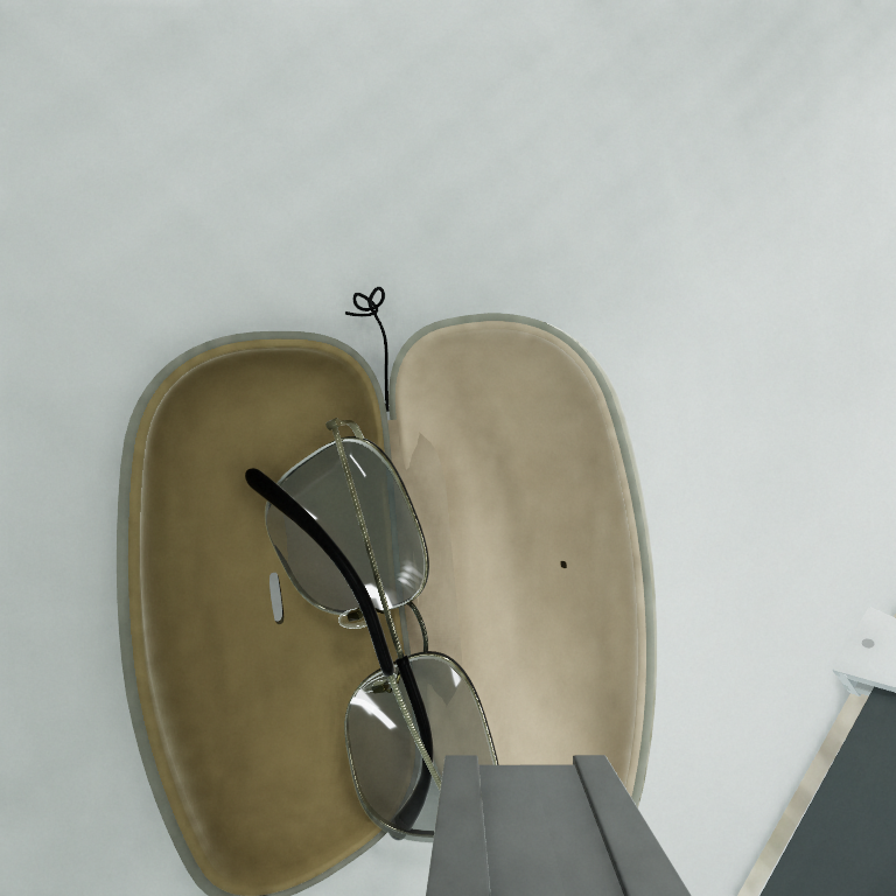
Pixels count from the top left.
To get the tool pointing straight at the thin metal framed glasses located at (x=343, y=506), which way do I go and by how much?
(a) 0.05 metres right, then 0.03 metres down
(b) 0.05 metres left, then 0.03 metres up
(c) 0.05 metres right, then 0.03 metres up
(d) 0.05 metres left, then 0.03 metres down
b
Is the gap between the fingertips and the spot at pixel (x=156, y=764) smaller than 0.2 metres?
(a) No
(b) Yes
b
how far up or down should you move the gripper, in its own frame, to line up on the spot at pixel (x=152, y=392)?
(a) 0.07 metres down
(b) 0.07 metres up
b
What distance along the pointing axis separates the jaws from the thin metal framed glasses located at (x=343, y=506)?
(a) 0.06 metres
(b) 0.23 metres
(c) 0.15 metres
(d) 0.10 metres
d
what is distance of the spot at pixel (x=152, y=392) to the camera
(a) 0.06 metres
(b) 0.12 metres
b
the depth at the spot at pixel (x=564, y=603)?
(a) 0.31 metres
(b) 0.53 metres
(c) 0.18 metres
c
